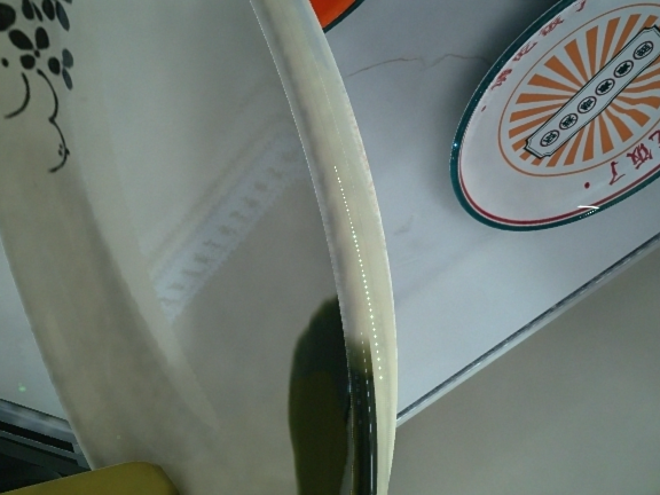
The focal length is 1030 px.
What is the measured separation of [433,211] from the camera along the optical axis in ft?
1.863

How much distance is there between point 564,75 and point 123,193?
355mm

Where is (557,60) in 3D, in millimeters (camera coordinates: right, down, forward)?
(110, -91, 502)

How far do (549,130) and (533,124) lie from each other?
0.046 ft

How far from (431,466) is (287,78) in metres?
0.723

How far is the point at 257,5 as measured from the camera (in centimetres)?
10.7

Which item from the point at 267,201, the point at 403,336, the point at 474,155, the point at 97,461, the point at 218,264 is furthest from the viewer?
the point at 403,336

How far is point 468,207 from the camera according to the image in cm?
53.9

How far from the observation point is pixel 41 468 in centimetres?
56.0

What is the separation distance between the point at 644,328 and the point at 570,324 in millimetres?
56

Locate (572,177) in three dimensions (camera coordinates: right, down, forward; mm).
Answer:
(136, -40, 580)

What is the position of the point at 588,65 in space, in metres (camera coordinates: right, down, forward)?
(0.129, -0.090, 0.515)

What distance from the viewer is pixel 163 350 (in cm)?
20.9

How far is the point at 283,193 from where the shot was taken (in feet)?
0.482

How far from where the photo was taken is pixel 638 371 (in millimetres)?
748

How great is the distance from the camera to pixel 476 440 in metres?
0.790

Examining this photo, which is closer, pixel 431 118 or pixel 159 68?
pixel 159 68

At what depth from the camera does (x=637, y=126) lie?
57.2cm

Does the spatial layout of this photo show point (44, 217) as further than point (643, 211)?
No

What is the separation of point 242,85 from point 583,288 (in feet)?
1.994

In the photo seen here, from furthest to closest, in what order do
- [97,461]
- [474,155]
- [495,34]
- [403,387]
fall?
[403,387] > [474,155] > [495,34] > [97,461]

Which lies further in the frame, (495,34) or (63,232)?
(495,34)

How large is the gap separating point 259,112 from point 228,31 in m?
0.013
